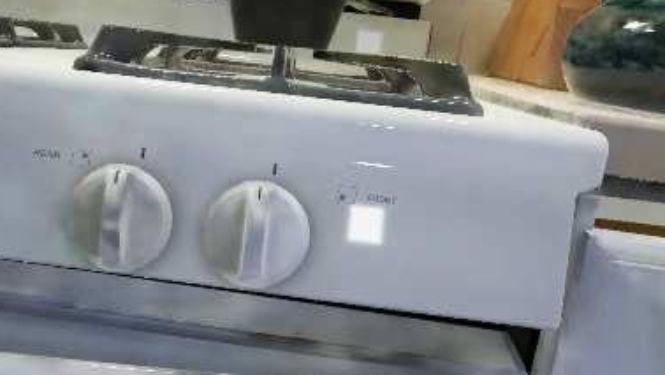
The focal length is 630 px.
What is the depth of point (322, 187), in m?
0.35
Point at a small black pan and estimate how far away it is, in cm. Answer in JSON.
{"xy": [277, 11], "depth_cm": 44.3}
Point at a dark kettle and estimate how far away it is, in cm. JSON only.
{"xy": [643, 64], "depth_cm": 44.1}
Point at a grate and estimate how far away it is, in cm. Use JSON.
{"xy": [6, 30], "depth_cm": 63.1}
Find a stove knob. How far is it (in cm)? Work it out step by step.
Pixel: (116, 199)
Endpoints: (96, 170), (143, 265)
Apparent size = √((143 − 96)² + (265 − 170)²) = 106 px
True size ≈ 5.7 cm
Depth = focal length × true size / apparent size = 630 × 5.7 / 106 = 33.9 cm
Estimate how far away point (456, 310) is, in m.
0.34
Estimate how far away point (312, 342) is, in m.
0.36
